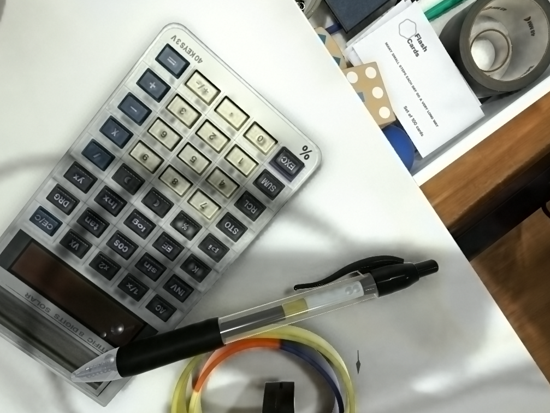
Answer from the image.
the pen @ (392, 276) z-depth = 127 mm.
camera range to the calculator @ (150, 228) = 123 mm.
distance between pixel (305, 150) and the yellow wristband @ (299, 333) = 73 mm.
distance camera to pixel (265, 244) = 137 mm.
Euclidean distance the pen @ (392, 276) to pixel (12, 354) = 162 mm.
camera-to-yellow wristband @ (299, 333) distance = 135 mm.
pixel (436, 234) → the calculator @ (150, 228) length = 113 mm.
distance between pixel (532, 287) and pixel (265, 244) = 1122 mm.
